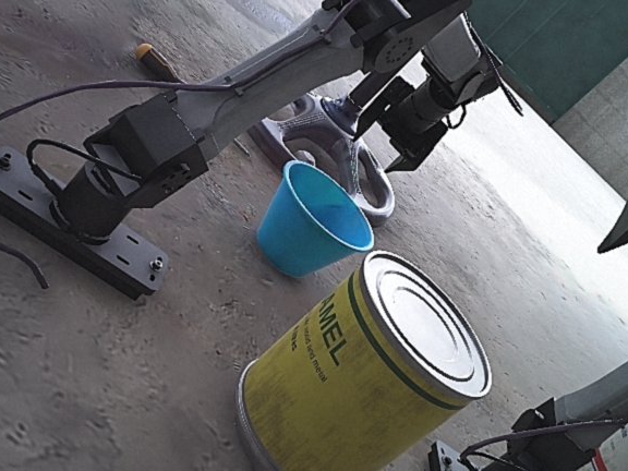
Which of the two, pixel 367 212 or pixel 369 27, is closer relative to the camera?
pixel 369 27

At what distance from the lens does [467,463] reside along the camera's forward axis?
921 millimetres

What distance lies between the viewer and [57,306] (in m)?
0.677

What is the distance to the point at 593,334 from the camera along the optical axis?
6.625 feet

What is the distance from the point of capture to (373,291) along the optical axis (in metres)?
0.650

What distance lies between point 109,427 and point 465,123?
8.010ft

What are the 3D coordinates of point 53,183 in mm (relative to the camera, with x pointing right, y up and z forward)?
(-255, 51, 730)

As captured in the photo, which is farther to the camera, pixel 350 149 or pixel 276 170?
pixel 350 149

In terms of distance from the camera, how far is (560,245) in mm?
2556

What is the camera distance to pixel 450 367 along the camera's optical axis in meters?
0.655

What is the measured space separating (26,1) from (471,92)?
2.061ft

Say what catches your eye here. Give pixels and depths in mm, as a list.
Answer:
- blue container [306, 219]: 935 mm
- yellow can [334, 362]: 643 mm

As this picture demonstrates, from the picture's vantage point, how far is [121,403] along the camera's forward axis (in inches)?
25.62

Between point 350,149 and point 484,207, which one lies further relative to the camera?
point 484,207

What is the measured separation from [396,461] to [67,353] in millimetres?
434

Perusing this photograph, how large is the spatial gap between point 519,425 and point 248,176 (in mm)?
547

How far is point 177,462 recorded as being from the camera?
64.8 centimetres

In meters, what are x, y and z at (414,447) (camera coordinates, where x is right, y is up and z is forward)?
(0.132, -0.276, 0.940)
